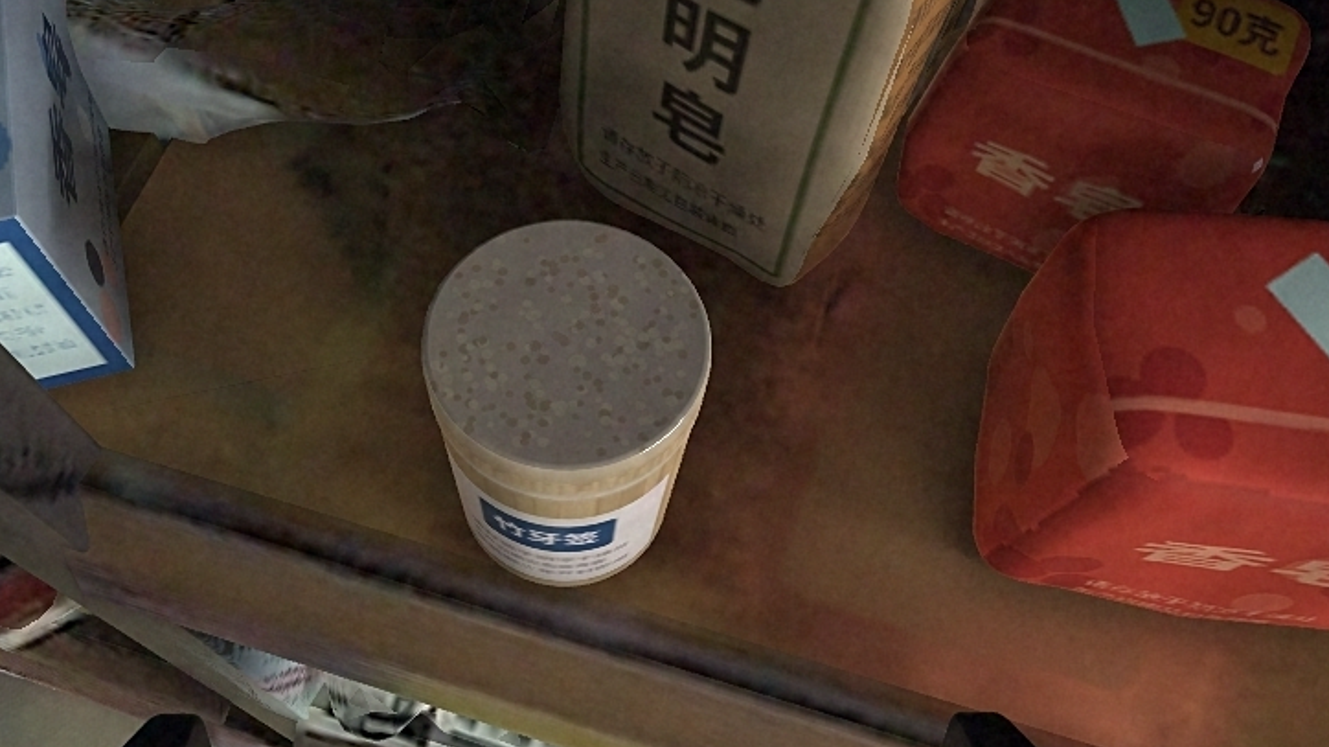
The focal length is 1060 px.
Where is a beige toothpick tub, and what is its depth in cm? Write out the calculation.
Position in the image: (554, 558)
Endpoints: (463, 508), (665, 511)
Size in pixels = √((665 − 463)² + (511 − 508)²) = 202 px
Physical size ≈ 4.0 cm
Distance from the camera = focal length × physical size ÷ size in pixels = 1060 × 4.0 ÷ 202 = 21.0 cm
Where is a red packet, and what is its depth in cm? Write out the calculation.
Position in the image: (1054, 94)
Endpoints: (945, 59), (1261, 174)
Size in pixels = √((1261 − 945)² + (174 − 59)²) = 336 px
Physical size ≈ 6.5 cm
Distance from the camera = focal length × physical size ÷ size in pixels = 1060 × 6.5 ÷ 336 = 20.5 cm
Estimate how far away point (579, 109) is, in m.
0.245
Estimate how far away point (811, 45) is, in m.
0.186
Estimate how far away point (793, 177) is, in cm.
21.5
